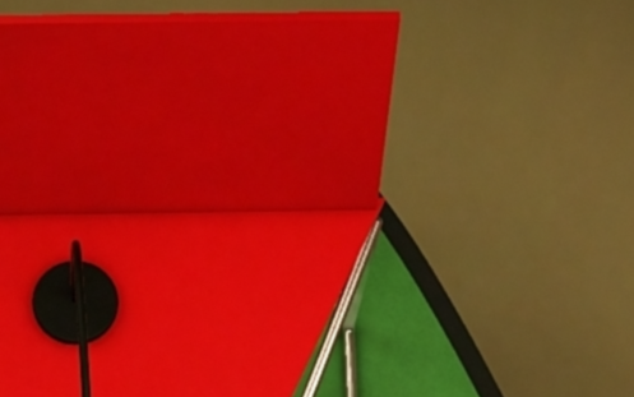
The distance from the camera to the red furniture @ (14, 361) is 4.1 m.
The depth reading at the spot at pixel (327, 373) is 4.6 m.
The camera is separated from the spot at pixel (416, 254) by 4.7 m.
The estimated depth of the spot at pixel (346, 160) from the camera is 4.1 m.
